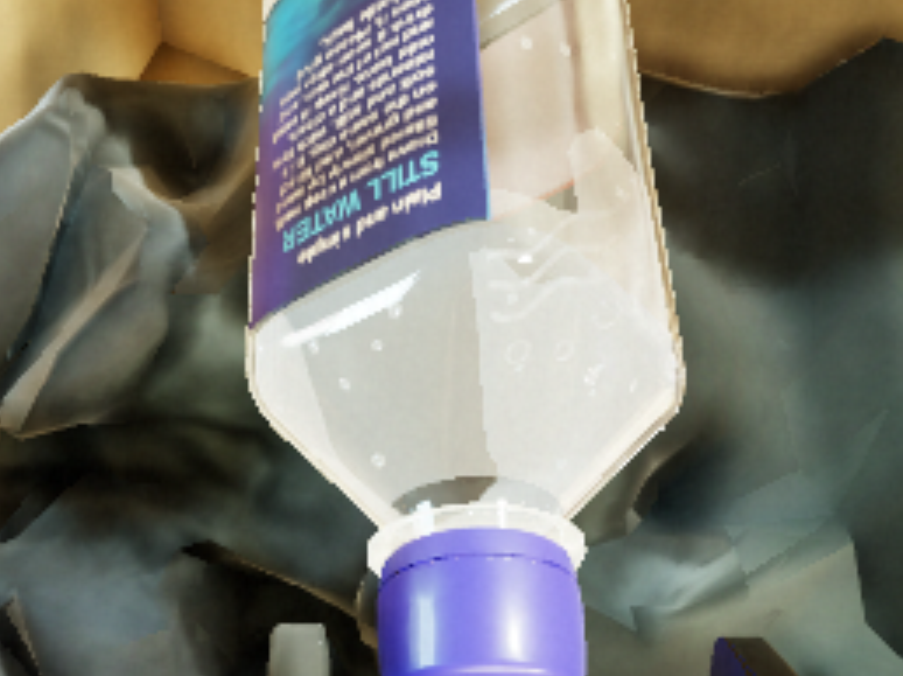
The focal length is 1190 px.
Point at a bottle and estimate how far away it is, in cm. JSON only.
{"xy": [432, 345], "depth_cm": 17.0}
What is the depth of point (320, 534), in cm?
21.5
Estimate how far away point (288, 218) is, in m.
0.195
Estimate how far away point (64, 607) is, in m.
0.235
